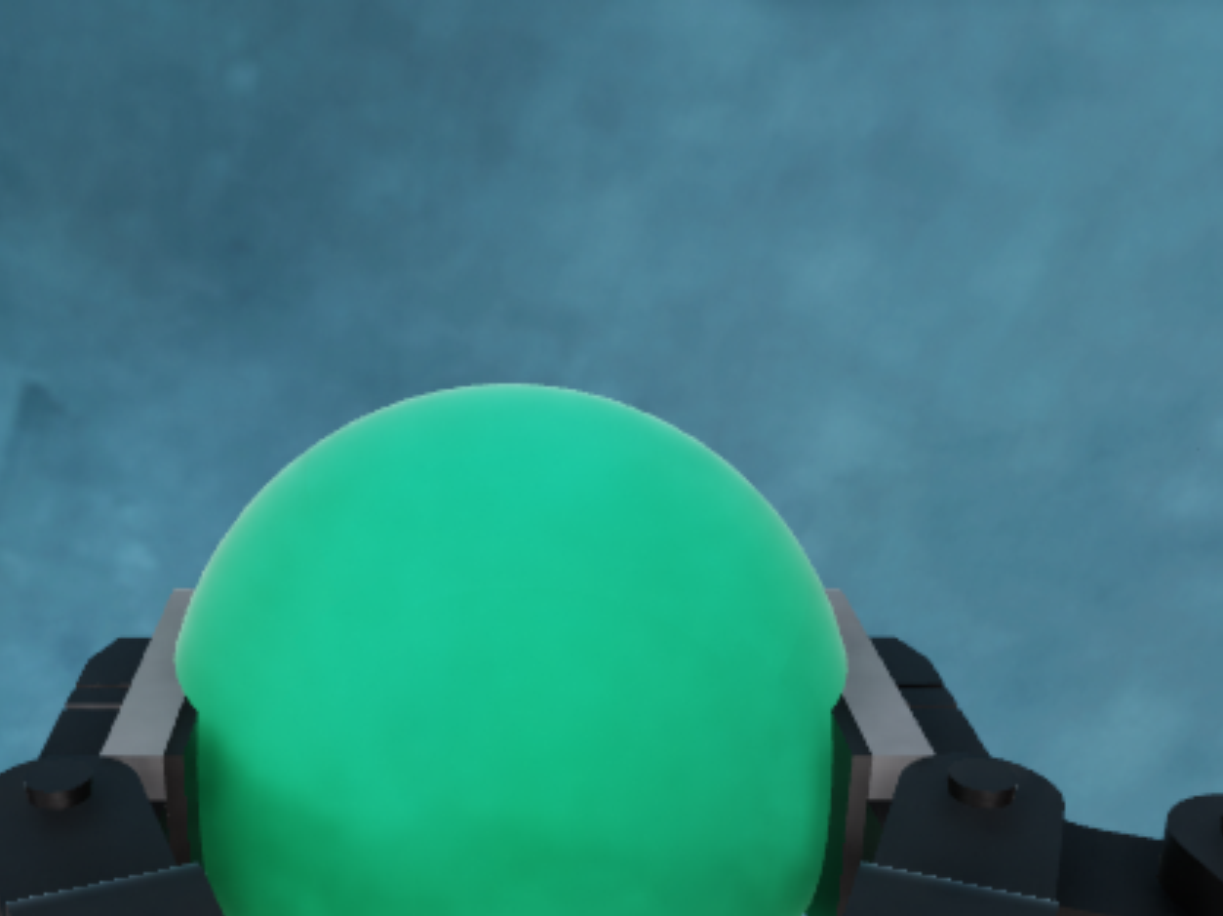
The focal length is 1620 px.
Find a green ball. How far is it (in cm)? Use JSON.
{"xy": [463, 624], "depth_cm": 12.3}
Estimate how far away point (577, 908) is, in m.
0.123
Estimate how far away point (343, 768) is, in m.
0.124
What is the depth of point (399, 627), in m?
0.125
